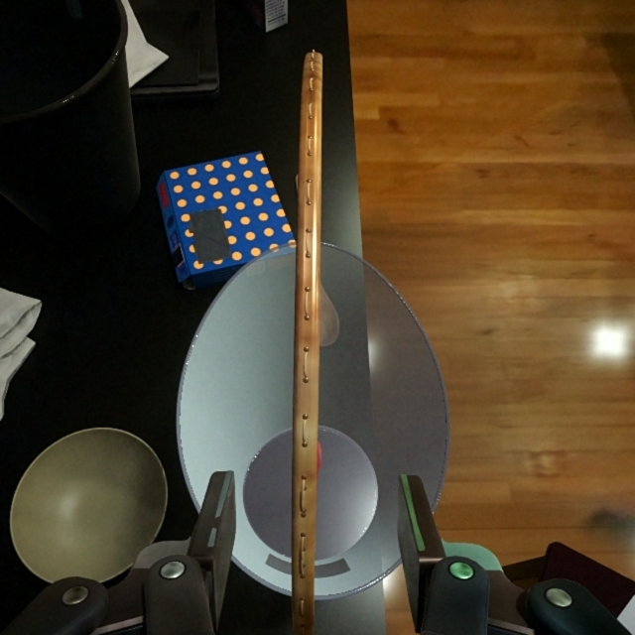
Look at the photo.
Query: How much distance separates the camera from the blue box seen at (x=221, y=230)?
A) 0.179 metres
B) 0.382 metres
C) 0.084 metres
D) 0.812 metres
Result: D) 0.812 metres
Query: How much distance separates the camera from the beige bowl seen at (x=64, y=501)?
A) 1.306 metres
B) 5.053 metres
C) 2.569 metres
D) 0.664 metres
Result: D) 0.664 metres
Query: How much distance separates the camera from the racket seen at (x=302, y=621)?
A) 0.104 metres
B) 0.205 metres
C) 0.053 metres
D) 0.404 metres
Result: B) 0.205 metres
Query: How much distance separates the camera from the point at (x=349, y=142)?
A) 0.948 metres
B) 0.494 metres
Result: A) 0.948 metres
